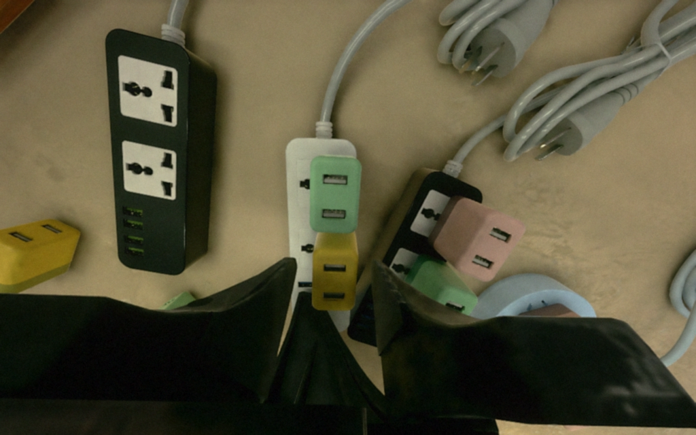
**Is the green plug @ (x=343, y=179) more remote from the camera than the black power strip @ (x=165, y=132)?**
No.

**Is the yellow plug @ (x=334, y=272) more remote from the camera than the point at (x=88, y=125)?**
No.

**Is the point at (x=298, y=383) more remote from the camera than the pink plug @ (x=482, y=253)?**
Yes.

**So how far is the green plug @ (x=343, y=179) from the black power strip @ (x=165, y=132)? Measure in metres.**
Approximately 0.125 m.

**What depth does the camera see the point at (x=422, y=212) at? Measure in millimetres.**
Approximately 178 mm.

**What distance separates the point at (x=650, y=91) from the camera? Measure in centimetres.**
Approximately 17.7 cm.

